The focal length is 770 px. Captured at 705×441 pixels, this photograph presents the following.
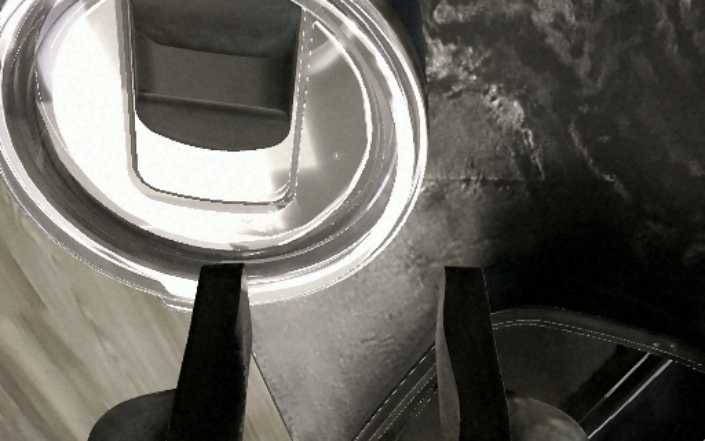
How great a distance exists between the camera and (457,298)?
0.125 meters

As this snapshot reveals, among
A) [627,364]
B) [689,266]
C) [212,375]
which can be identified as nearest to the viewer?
[212,375]

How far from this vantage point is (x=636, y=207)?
0.963 ft

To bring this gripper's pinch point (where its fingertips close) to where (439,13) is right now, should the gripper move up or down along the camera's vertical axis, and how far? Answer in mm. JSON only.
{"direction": "up", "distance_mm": 80}

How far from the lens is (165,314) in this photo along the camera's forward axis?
5.338ft

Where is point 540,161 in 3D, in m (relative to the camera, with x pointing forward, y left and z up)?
(0.281, -0.069, 0.021)

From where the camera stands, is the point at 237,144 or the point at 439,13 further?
the point at 439,13

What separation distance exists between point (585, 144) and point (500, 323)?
7.2cm

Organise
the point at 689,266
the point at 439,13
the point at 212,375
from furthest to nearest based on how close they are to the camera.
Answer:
the point at 689,266, the point at 439,13, the point at 212,375

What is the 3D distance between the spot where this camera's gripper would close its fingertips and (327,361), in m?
0.224

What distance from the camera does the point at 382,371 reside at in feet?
1.184

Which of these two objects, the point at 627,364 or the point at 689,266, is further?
the point at 627,364

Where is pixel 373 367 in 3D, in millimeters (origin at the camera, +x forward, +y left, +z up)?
(359, -10, -68)

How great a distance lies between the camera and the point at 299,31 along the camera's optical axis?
147mm

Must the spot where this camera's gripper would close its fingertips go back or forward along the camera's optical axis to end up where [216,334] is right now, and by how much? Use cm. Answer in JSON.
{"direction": "back", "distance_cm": 2.1}

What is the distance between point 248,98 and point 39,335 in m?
1.691

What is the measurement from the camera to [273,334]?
0.346 m

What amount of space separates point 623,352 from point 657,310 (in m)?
0.037

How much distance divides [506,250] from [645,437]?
12.4 centimetres

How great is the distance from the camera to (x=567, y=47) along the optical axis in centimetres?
25.2

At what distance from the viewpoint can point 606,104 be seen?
0.869 feet

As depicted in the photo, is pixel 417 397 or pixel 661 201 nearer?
pixel 661 201

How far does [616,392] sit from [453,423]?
10.74 inches

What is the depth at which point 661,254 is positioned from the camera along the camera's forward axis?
308 mm

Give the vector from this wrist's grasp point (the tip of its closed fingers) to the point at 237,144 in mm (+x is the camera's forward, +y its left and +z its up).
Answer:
(24, 23, 31)

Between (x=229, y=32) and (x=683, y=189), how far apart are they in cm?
20.5

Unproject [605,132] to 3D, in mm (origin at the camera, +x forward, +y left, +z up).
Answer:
(272, -89, 31)
